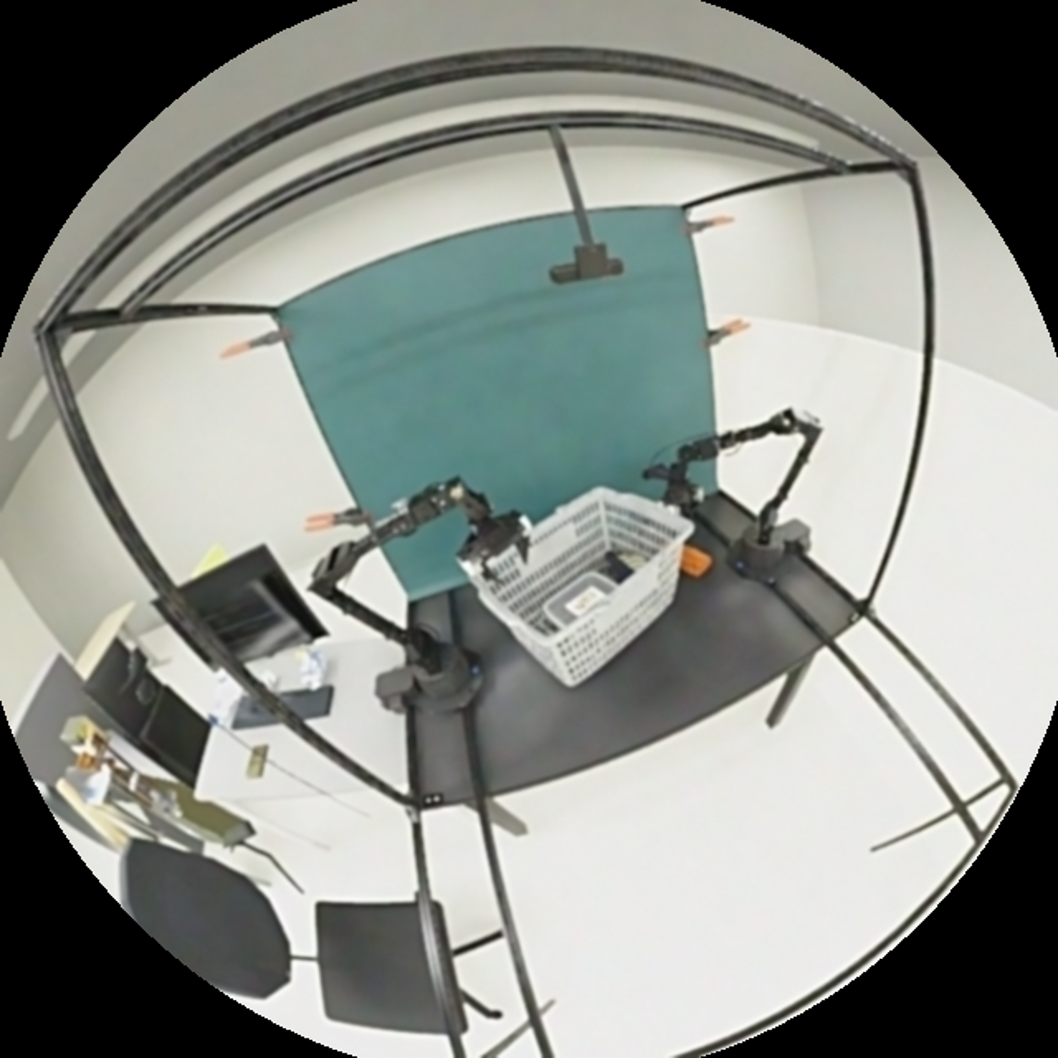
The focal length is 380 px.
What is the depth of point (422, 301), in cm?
82.1
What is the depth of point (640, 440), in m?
1.154
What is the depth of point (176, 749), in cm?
107.2
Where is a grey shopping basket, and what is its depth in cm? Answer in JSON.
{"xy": [633, 594], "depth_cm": 78.7}
